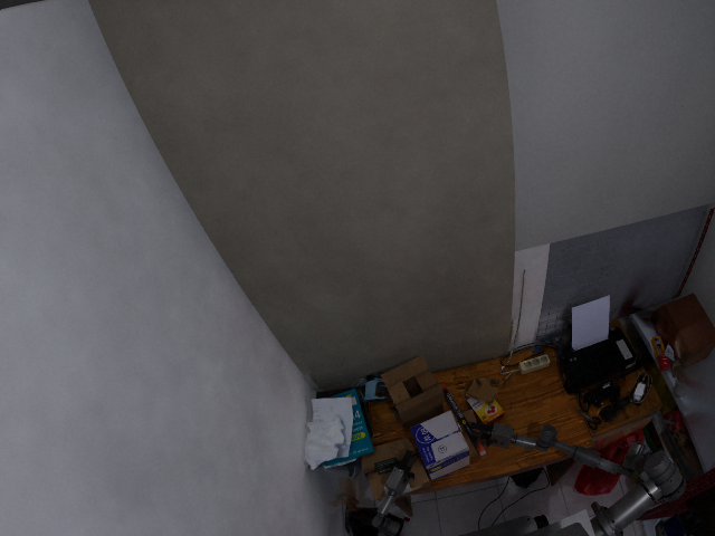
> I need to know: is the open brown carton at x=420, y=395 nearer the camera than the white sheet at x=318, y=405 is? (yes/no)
Yes
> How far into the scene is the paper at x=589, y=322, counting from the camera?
Roughly 1.43 metres
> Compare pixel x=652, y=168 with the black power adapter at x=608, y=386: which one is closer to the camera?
Pixel x=652, y=168
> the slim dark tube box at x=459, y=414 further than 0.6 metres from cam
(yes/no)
Yes
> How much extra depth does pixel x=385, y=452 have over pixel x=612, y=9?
Roughly 0.74 metres
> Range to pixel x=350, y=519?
Roughly 1.70 metres
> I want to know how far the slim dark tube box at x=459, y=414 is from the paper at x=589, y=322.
Roughly 0.76 metres
